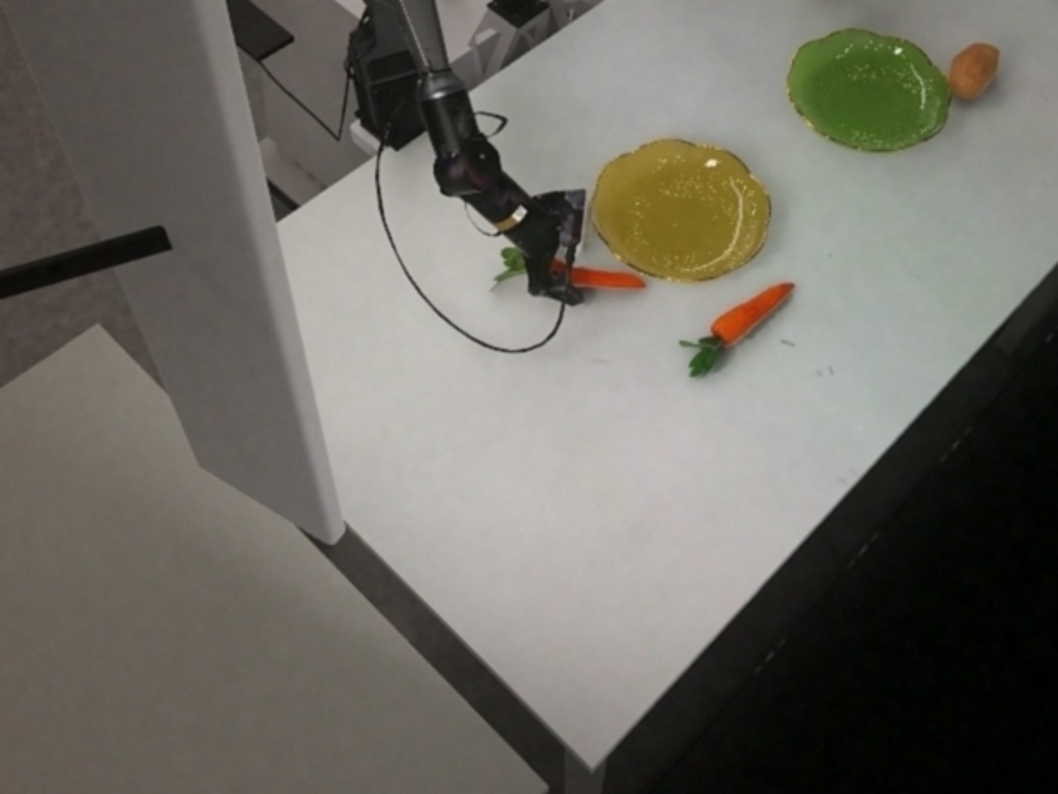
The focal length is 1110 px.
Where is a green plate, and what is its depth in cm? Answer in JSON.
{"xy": [826, 75], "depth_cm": 170.7}
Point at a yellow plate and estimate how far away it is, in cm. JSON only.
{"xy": [670, 206], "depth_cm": 155.5}
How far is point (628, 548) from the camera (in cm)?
129.0
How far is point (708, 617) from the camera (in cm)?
125.3
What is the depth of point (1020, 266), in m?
1.541
